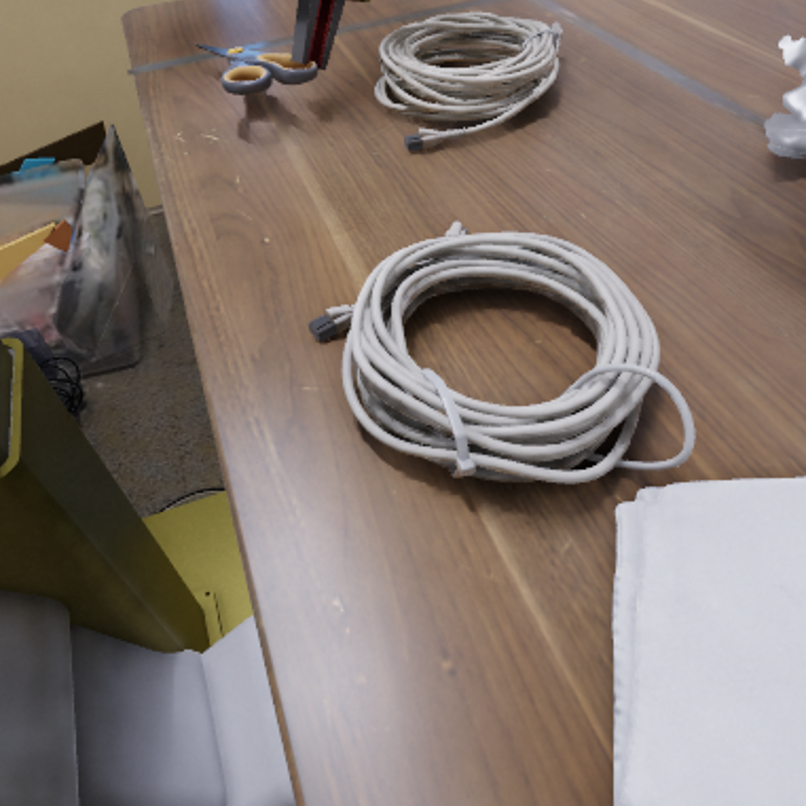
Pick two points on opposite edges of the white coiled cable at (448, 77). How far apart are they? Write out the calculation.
True span ≈ 17.0 cm
Opposite edges: (377, 99), (560, 43)
Span in the image = √((560 - 377)² + (99 - 43)²) = 191 px
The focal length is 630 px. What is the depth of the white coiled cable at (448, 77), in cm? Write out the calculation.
Distance = focal length × true span / span in the image = 630 × 17.0 / 191 = 56.1 cm
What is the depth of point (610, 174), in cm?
46.8
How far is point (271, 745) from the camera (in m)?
0.600
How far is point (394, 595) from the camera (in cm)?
26.5
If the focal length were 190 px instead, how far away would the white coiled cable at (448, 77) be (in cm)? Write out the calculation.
Distance = focal length × true span / span in the image = 190 × 17.0 / 191 = 16.9 cm
